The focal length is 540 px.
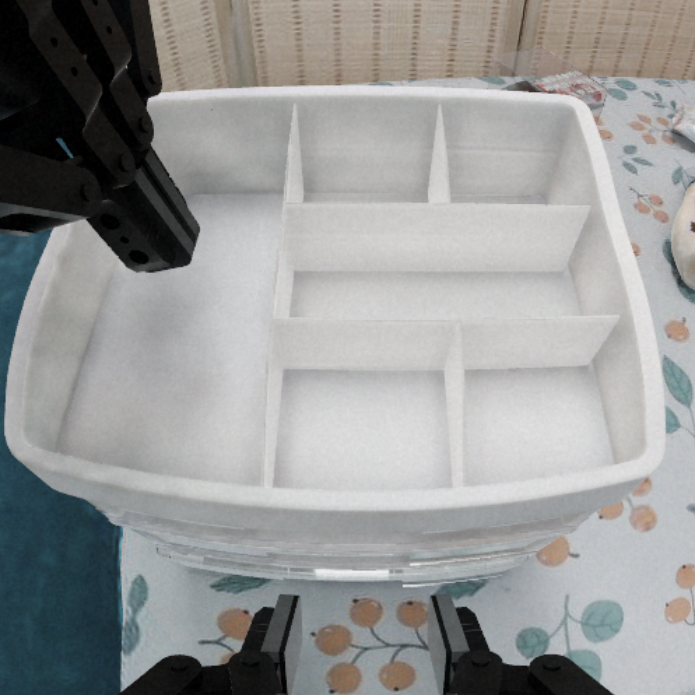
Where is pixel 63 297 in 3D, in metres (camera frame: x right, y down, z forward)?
(-0.106, -0.015, 0.182)

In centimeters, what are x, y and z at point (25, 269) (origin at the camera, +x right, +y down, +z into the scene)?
(-32.8, -6.7, 47.9)

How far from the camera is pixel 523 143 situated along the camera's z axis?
0.704ft

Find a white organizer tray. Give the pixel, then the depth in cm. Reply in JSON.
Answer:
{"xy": [446, 249], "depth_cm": 20.6}

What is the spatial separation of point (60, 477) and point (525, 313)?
180 millimetres

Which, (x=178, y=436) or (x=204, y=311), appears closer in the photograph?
(x=178, y=436)

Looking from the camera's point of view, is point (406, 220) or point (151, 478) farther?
point (406, 220)

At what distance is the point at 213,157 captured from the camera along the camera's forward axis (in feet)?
0.745

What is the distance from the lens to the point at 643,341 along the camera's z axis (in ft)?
0.509

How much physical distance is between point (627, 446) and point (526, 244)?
0.088m

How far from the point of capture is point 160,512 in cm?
17.1

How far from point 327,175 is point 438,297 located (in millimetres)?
77

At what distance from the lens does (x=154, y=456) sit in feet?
0.587

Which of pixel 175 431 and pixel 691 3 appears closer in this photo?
pixel 175 431

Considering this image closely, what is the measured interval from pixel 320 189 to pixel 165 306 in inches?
3.55

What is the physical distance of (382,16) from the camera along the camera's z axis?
0.757 meters

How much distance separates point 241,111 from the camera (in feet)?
0.674

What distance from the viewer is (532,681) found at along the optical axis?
0.389 ft
